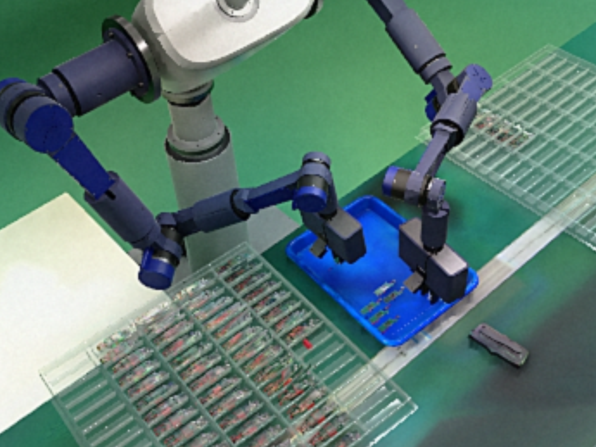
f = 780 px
i need the depth for the surface at (190, 220)
Measure in feet.
4.9 feet
Please tell me whether the surface at (484, 245) or the surface at (425, 420) is farther from the camera.
the surface at (484, 245)
From this vantage point, how far off is the surface at (106, 201) in feet?
4.3 feet
How far does the camera sit from the dark elongated block near (505, 352) in feet?
4.8 feet
